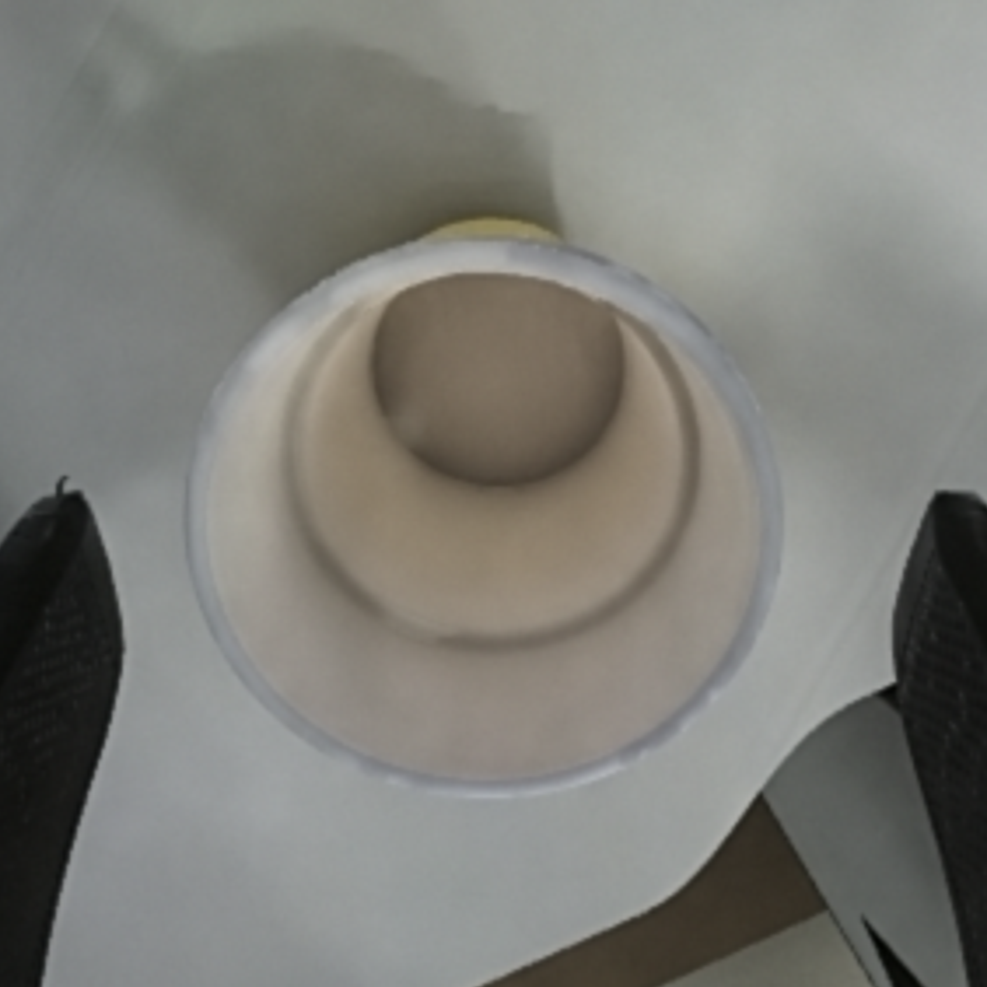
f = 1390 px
From the camera, how far is the paper cup at (491,414)? Roughly is fine. Say it as you would aloud.

twenty-five centimetres

Tell me how wide the paper cup at (491,414) is. Roughly is fine. Say it as you would aloud.

seven centimetres

